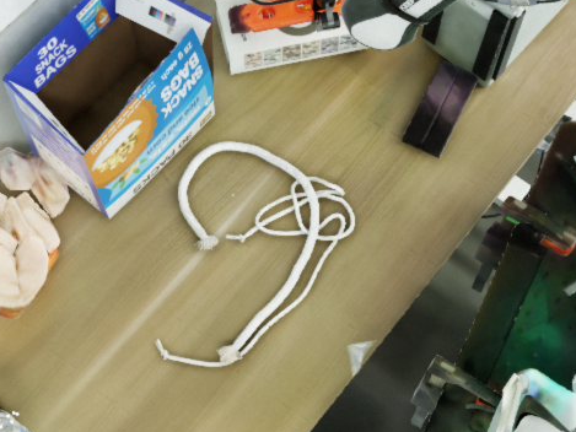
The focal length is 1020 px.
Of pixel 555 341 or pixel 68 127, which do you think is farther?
pixel 68 127

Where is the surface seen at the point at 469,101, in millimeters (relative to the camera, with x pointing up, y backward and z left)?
(182, -1625, -289)

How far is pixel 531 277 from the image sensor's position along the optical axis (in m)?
1.29

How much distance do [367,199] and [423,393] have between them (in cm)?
36.3

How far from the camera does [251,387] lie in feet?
4.72

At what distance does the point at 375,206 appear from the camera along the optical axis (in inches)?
61.09

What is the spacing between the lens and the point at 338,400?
2.04 m

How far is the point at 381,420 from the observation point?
202.4 centimetres

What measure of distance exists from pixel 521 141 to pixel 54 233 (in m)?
0.73

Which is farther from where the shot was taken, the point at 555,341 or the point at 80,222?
the point at 80,222

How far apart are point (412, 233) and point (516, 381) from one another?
48.8 centimetres

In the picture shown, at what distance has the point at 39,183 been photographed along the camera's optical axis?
152.6cm

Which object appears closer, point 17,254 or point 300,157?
point 17,254

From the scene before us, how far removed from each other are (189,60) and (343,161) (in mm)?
298

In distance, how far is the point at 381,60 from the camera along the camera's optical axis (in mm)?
1655

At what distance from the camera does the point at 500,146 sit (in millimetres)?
1593

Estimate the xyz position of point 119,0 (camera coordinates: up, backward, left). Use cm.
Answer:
(31.0, -147.3, 24.2)
